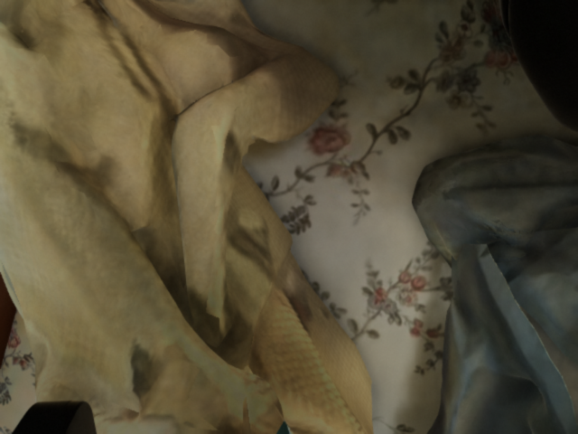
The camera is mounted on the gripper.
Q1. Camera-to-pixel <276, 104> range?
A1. Around 21.8 centimetres

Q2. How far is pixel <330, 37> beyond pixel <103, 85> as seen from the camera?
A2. Around 10.7 centimetres

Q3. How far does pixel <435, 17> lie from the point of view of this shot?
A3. Around 26.2 centimetres

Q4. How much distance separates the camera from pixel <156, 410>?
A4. Around 13.9 centimetres

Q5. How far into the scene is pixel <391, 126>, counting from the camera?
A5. Around 27.7 centimetres

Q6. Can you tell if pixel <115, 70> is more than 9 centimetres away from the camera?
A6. Yes

